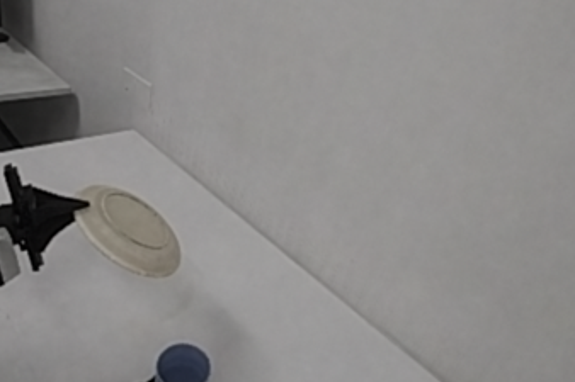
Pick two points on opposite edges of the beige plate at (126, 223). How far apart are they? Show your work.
Real span ≈ 19.0 cm
Edges: (83, 186), (171, 274)
Span in pixels = √((171 - 83)² + (274 - 186)²) = 124 px
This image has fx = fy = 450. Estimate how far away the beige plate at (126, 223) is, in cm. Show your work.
Distance from the camera = focal length · real span / span in pixels = 450 · 19.0 / 124 = 69.0 cm
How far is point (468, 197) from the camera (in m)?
0.731
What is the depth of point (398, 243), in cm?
84.6
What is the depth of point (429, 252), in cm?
80.3
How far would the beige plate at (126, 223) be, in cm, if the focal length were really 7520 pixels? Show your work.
Distance from the camera = focal length · real span / span in pixels = 7520 · 19.0 / 124 = 1152.3 cm
